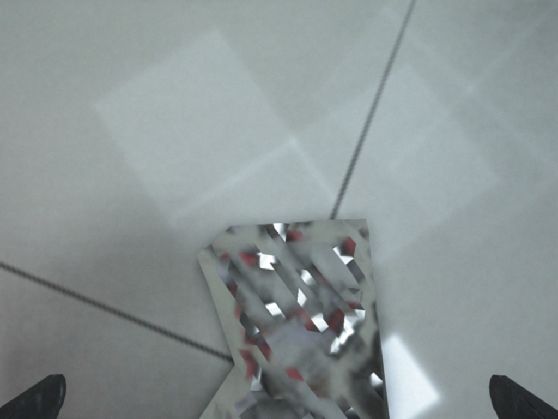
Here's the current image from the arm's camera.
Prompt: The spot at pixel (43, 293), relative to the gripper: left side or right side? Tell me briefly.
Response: left

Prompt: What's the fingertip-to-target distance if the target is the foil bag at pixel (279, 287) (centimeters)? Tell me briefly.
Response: Estimated at 5.3 centimeters.

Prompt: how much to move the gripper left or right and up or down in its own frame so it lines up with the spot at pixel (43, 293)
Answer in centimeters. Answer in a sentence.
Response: To center the spot at pixel (43, 293) on the tool axis, the gripper moves 9.4 centimeters to the left and 1.5 centimeters down.

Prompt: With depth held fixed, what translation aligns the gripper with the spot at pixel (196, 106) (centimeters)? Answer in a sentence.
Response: The offset is 3.5 centimeters to the left and 5.5 centimeters up.

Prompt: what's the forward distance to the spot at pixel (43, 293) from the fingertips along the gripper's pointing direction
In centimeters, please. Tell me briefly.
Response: Something like 6.5 centimeters.

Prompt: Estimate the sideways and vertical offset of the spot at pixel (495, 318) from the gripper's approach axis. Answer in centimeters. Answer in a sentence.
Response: The sideways and vertical offset from the gripper's axis to the spot at pixel (495, 318) is 8.6 centimeters to the right and 2.3 centimeters down.

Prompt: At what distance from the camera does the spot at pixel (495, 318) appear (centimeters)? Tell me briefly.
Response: Looks like 18.7 centimeters.

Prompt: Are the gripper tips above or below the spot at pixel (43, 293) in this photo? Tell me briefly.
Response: In the photo, the gripper tips are below the spot at pixel (43, 293).

